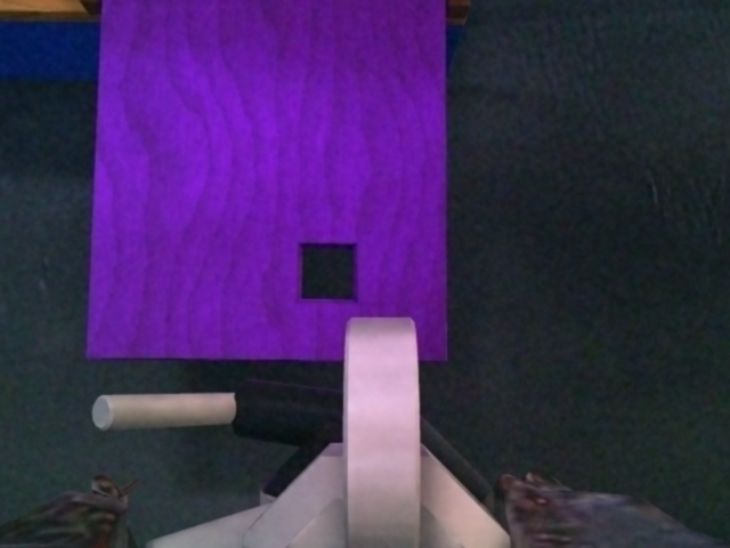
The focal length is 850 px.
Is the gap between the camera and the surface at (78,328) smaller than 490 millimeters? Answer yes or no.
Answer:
yes
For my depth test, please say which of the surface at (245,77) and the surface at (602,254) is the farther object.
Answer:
the surface at (602,254)
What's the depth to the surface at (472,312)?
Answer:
approximately 227 millimeters
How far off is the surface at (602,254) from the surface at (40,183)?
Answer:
approximately 153 millimeters
